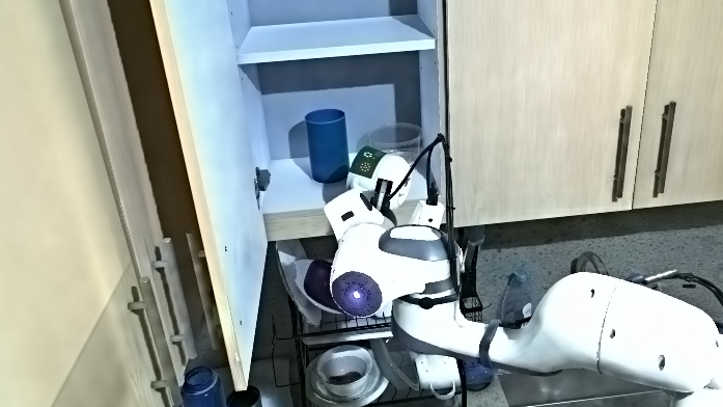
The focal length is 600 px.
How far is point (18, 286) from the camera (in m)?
0.52
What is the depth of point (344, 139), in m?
1.36
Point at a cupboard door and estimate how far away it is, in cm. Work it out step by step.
Pixel: (563, 134)
Opposite edges: (446, 18), (654, 14)
Size in the image = √((654 - 446)² + (18 - 14)²) = 208 px
Real size ≈ 40.2 cm
Distance = focal length × real size / size in the image = 600 × 40.2 / 208 = 116.0 cm
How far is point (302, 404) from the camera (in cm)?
147.3
